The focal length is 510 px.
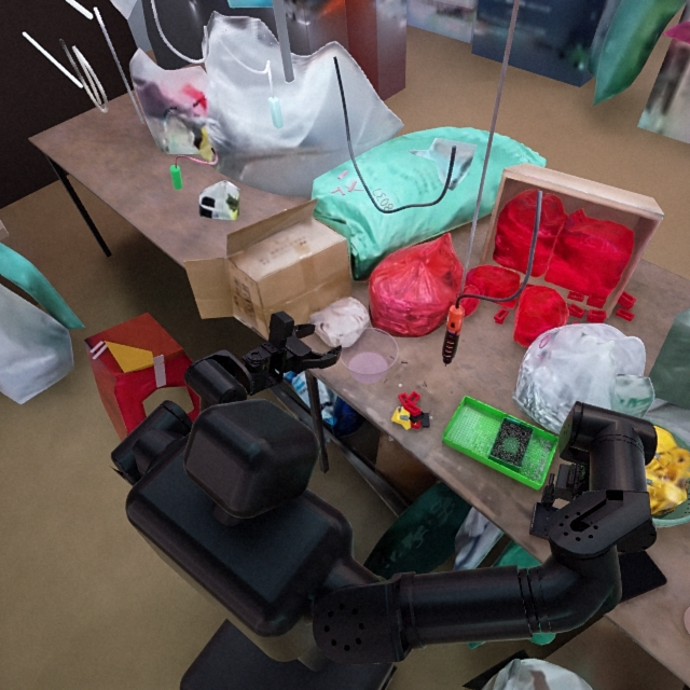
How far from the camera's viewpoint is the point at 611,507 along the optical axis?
64.3 cm

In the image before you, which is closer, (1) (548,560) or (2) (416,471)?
(1) (548,560)

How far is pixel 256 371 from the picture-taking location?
108.4 cm

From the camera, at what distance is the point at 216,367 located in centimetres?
105.6

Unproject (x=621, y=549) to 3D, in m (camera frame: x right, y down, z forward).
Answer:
(0.379, 0.280, 0.697)

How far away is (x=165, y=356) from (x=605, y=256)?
4.702ft

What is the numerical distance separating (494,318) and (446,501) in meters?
0.618

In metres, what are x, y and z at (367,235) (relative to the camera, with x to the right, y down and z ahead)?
(0.069, -0.343, 1.594)

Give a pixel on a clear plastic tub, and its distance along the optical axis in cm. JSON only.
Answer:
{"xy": [366, 359], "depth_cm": 147.9}

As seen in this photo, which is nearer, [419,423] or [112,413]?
[419,423]

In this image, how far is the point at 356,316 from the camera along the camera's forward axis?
151.9cm

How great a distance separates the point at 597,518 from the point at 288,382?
5.405 feet

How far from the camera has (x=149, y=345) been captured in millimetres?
1824

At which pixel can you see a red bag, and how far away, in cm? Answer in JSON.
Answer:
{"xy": [587, 267], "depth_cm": 146.8}

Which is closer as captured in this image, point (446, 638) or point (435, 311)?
point (446, 638)

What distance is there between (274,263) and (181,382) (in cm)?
73.2

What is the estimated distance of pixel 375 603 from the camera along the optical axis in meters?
0.631

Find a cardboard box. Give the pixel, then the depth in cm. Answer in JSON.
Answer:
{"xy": [246, 281], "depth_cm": 142.9}

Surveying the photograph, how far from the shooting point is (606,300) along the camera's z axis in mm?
1530

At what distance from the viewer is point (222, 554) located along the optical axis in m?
0.697
